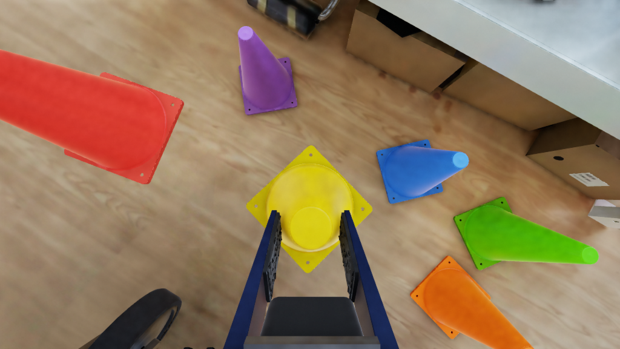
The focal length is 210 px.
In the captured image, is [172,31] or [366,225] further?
[172,31]

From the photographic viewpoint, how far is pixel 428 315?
46.6 centimetres

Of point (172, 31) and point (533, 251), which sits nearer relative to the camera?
point (533, 251)

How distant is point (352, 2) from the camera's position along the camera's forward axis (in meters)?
0.53

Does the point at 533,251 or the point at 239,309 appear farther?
the point at 533,251

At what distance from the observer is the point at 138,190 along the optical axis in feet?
1.63

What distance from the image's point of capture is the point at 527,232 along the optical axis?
0.37 meters

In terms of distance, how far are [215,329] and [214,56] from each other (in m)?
0.65

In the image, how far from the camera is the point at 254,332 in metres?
0.09

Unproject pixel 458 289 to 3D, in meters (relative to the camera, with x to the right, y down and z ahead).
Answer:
(0.293, 0.227, 0.411)

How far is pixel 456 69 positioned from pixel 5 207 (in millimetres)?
1057

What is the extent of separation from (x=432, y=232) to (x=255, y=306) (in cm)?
50.2

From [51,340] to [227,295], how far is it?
410mm

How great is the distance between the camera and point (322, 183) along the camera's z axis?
7.47 inches

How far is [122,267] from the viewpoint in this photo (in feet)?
1.58

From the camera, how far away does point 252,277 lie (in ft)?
0.33

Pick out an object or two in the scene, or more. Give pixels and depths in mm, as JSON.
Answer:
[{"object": "orange cone", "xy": [448, 284], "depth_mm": 431}, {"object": "green cone", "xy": [496, 235], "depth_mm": 413}, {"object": "blue cone", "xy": [418, 160], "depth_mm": 389}, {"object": "purple cone", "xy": [262, 88], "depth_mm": 440}, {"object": "yellow cone", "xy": [305, 204], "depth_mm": 126}, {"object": "red cone", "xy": [115, 143], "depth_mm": 245}]

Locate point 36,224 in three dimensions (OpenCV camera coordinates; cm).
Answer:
(-64.7, 11.8, 49.4)
